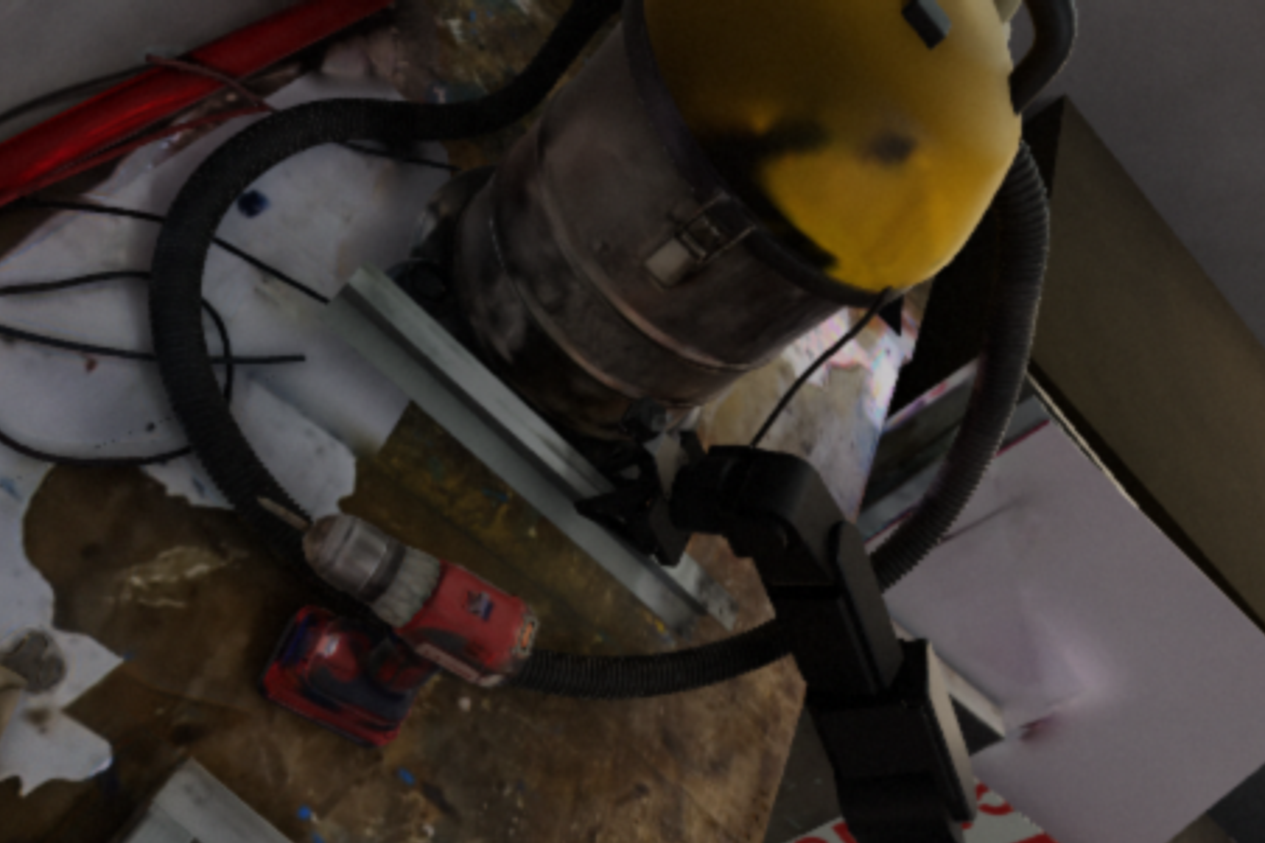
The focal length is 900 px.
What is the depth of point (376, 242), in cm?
93.2
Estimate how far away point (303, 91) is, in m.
0.950
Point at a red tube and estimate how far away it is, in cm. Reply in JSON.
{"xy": [54, 149], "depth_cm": 72.8}
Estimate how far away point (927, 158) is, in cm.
59.3
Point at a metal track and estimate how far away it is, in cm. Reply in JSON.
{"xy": [404, 359], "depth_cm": 77.9}
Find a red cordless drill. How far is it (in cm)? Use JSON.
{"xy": [323, 676], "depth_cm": 67.0}
